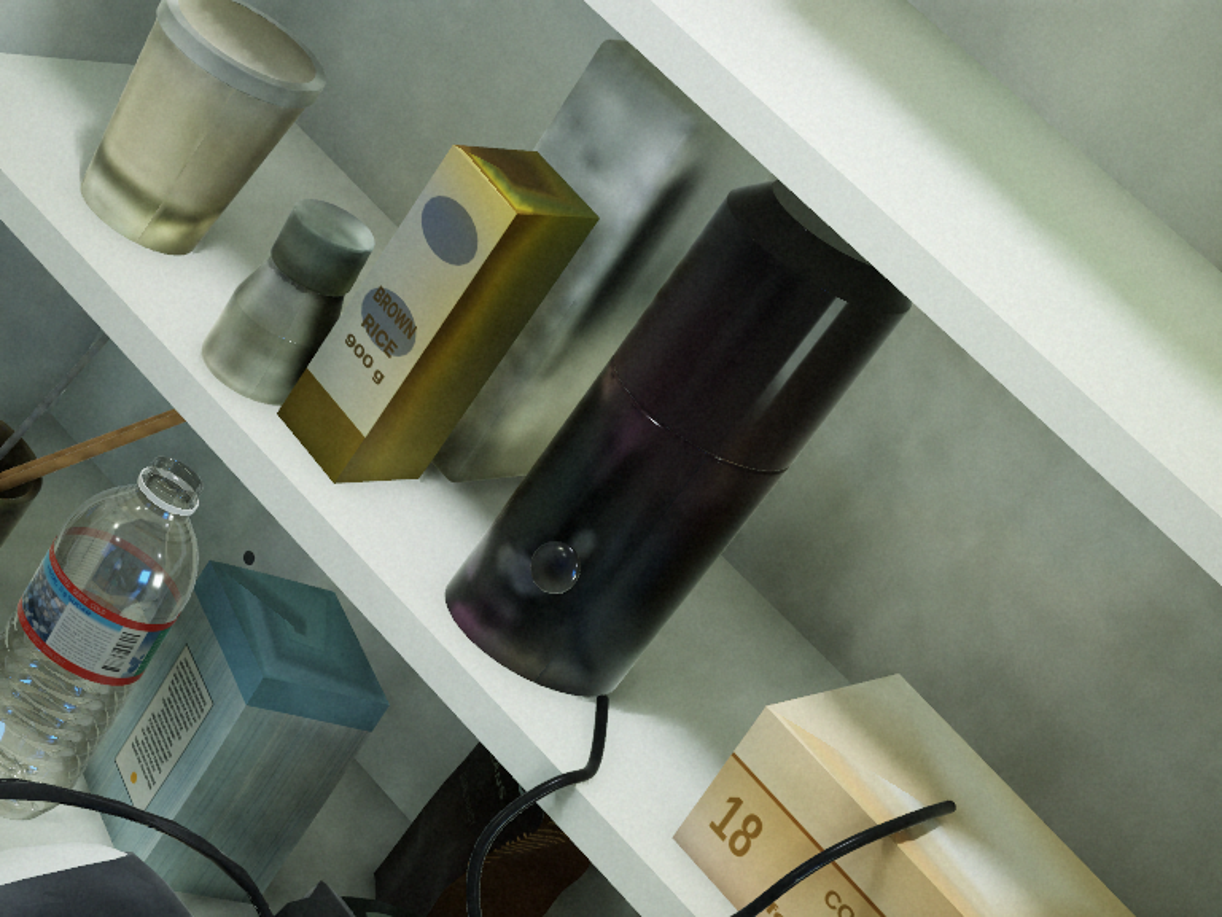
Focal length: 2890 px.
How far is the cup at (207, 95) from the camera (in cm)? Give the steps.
Real size ≈ 12.0 cm
Opposite edges: (117, 232), (263, 12)
Size in the image = √((263 - 117)² + (232 - 12)²) = 264 px
Distance from the camera = focal length · real size / size in the image = 2890 · 12.0 / 264 = 131.4 cm
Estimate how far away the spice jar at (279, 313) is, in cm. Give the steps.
Real size ≈ 9.1 cm
Opposite edges: (230, 389), (347, 211)
Size in the image = √((347 - 230)² + (389 - 211)²) = 213 px
Distance from the camera = focal length · real size / size in the image = 2890 · 9.1 / 213 = 123.5 cm
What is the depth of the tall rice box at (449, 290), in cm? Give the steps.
Real size ≈ 16.2 cm
Opposite edges: (325, 472), (542, 157)
Size in the image = √((542 - 325)² + (472 - 157)²) = 383 px
Distance from the camera = focal length · real size / size in the image = 2890 · 16.2 / 383 = 122.2 cm
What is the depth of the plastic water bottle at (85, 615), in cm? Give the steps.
Real size ≈ 6.3 cm
Opposite edges: (30, 582), (153, 657)
Size in the image = √((153 - 30)² + (657 - 582)²) = 144 px
Distance from the camera = focal length · real size / size in the image = 2890 · 6.3 / 144 = 126.4 cm
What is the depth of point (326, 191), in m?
1.466
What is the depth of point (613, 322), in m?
1.280
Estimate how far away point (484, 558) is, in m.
1.182
